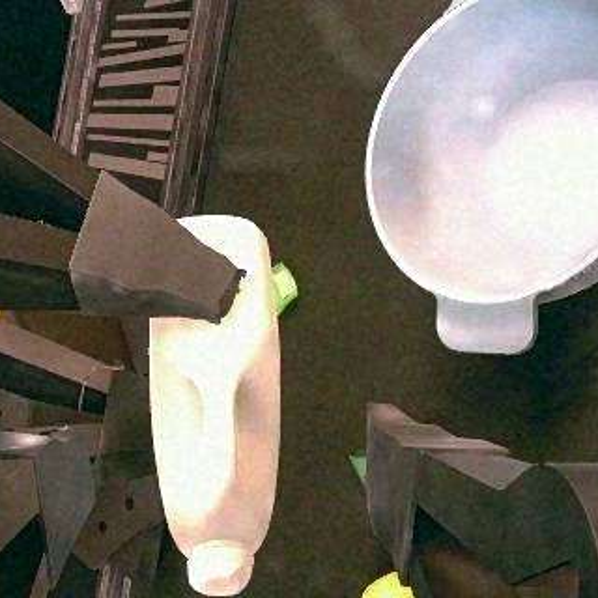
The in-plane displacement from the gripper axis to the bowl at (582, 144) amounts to 14.2 cm to the right and 6.9 cm up.
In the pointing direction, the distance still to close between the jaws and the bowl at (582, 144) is 17.0 cm.
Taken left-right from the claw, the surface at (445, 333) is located 8.2 cm to the right.
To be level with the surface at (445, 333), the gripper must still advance 14.1 cm.
